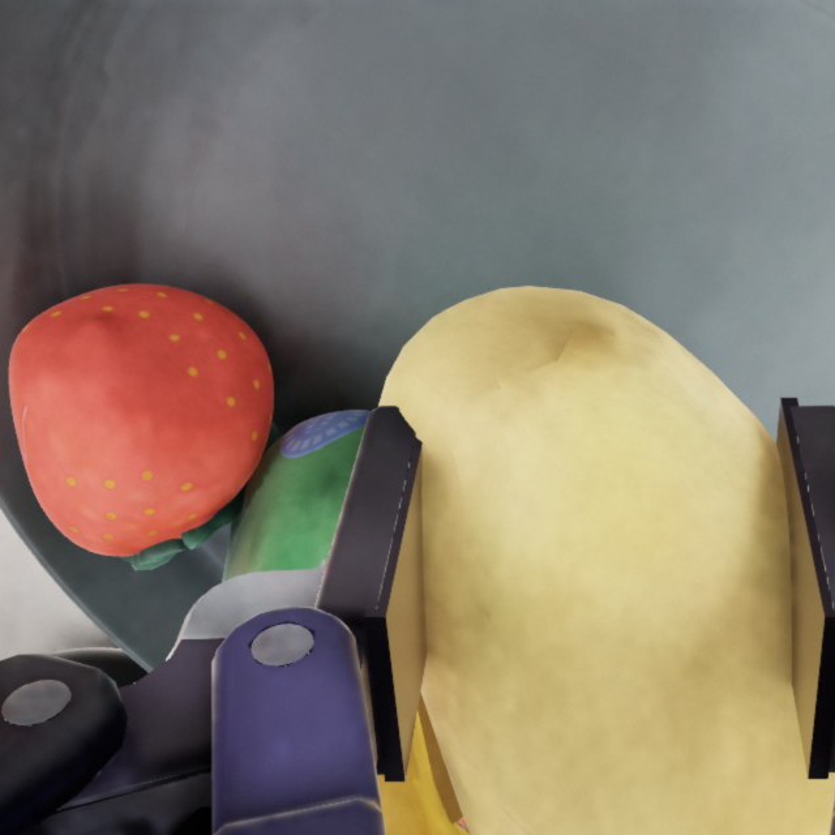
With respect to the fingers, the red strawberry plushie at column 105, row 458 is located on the left.
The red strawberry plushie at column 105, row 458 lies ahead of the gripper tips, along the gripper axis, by 2.7 in.
